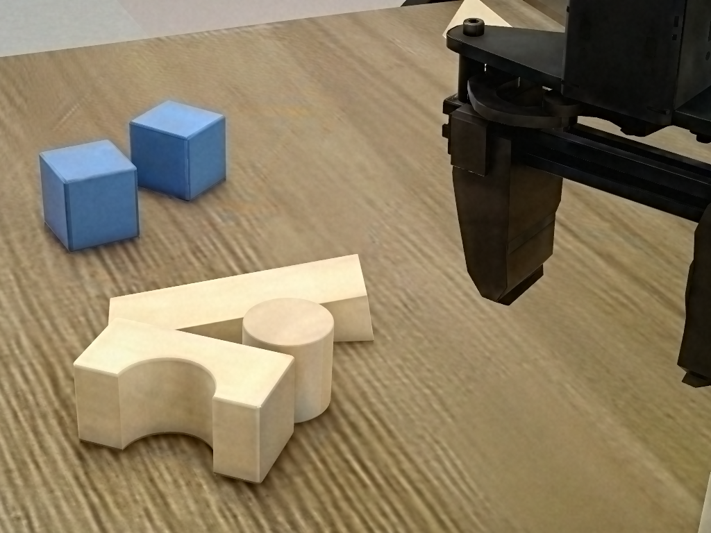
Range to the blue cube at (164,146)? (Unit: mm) 581
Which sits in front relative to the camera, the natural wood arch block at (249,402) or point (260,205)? natural wood arch block at (249,402)
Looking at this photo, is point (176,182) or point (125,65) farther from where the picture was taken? point (125,65)
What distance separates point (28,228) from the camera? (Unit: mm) 564
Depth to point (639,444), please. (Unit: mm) 455
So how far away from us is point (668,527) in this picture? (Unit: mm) 420
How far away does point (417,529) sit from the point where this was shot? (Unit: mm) 416
